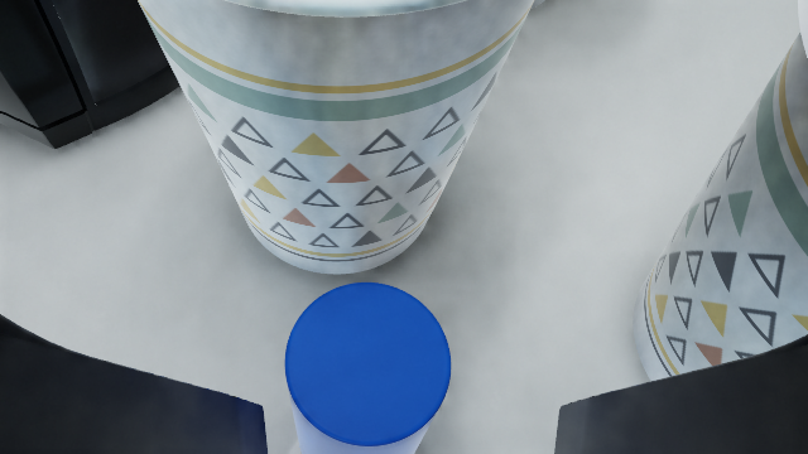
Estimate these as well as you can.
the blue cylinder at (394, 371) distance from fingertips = 1.1 centimetres
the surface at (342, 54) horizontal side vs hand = left
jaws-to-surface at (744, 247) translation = right by 6.2 centimetres, up by 2.1 centimetres and forward by 2.6 centimetres
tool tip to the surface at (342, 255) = 7.2 centimetres
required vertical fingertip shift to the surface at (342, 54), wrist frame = up by 5.9 centimetres
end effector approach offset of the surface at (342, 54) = 1.1 centimetres
